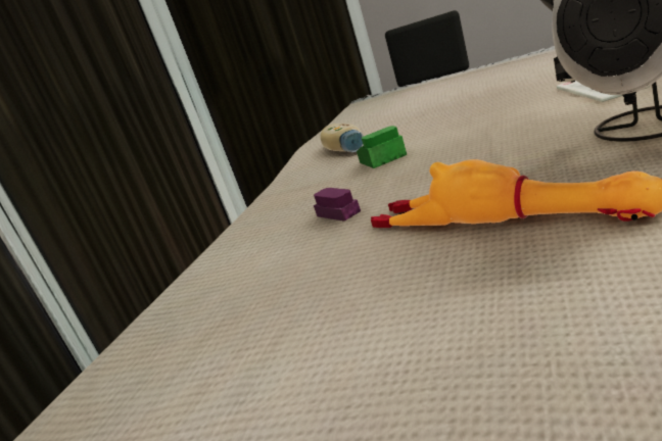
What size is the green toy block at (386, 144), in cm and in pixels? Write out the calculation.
Real span ≈ 8.7 cm
Endpoints: (357, 156), (403, 138)
Apparent span = √((403 - 357)² + (156 - 138)²) = 49 px
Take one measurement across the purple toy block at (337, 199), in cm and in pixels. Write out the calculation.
Real span ≈ 4.7 cm
Endpoints: (337, 187), (337, 220)
Apparent span = 220 - 187 = 33 px
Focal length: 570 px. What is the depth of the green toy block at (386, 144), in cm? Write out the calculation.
Depth = focal length · real span / apparent span = 570 · 8.7 / 49 = 101.2 cm
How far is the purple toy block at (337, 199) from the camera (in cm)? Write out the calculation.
Depth = focal length · real span / apparent span = 570 · 4.7 / 33 = 81.2 cm
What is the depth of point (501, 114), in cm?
102.1
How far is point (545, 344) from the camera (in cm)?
42.1
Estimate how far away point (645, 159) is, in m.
0.66
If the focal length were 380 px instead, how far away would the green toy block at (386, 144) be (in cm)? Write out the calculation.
Depth = focal length · real span / apparent span = 380 · 8.7 / 49 = 67.5 cm
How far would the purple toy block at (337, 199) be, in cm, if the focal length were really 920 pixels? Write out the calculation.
Depth = focal length · real span / apparent span = 920 · 4.7 / 33 = 131.0 cm
